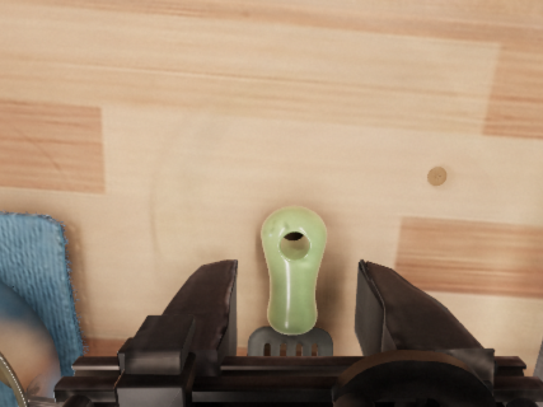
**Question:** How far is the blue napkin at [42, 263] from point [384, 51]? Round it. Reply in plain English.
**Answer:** Around 14cm.

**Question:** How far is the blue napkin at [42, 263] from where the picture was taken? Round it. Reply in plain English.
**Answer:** It's roughly 13cm from the lens.

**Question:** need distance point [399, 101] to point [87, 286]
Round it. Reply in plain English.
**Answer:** Looks like 14cm.

